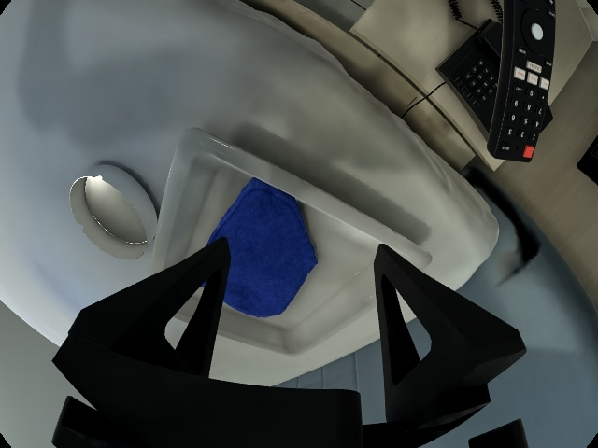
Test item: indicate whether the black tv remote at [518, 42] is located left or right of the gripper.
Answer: Right.
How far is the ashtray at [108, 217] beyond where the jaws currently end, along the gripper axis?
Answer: Around 10.7 centimetres.
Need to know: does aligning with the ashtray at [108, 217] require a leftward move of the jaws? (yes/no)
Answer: Yes.
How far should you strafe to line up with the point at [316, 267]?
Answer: 1.3 centimetres to the right.
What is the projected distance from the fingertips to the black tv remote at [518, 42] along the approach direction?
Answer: Around 5.6 centimetres.
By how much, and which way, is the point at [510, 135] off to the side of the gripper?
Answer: 14.7 centimetres to the right.
